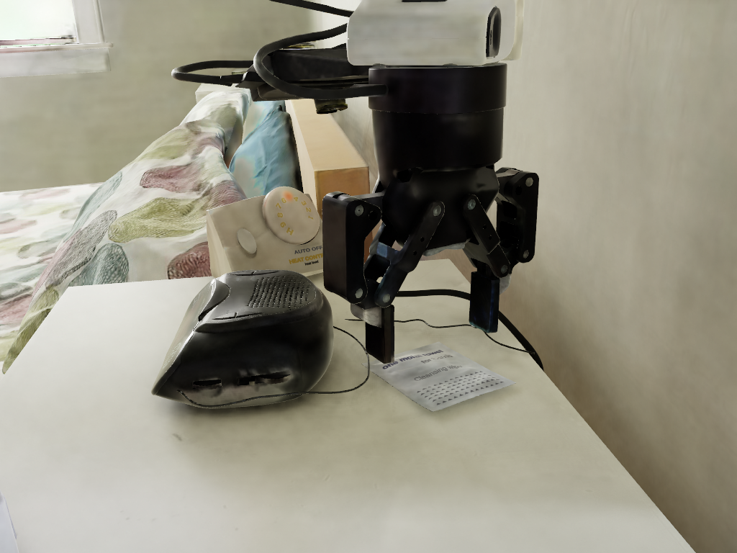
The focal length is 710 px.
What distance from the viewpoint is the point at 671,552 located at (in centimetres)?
30.5

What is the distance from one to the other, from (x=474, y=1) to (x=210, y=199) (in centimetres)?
64.7

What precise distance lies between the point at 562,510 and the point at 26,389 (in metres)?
0.34

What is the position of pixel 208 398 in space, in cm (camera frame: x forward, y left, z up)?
(41.8, 9.4, -7.2)

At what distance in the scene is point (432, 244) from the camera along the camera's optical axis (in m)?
0.42

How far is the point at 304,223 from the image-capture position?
64.9 centimetres

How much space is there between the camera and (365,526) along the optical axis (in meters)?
0.33

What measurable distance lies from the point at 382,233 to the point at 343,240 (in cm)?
4.7

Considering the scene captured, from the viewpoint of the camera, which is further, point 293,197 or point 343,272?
point 293,197

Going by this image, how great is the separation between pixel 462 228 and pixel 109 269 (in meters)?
0.54

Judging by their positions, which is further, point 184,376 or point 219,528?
point 184,376

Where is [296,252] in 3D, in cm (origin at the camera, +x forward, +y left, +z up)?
(64.0, 6.4, 2.2)

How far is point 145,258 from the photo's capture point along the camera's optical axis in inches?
32.07

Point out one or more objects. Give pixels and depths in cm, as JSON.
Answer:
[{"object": "small white packet", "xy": [432, 367], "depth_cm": 46.6}]

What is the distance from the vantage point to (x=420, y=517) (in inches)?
13.04

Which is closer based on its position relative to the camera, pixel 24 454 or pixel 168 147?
pixel 24 454

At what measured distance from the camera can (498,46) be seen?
1.130 ft

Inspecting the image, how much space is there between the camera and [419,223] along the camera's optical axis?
15.89 inches
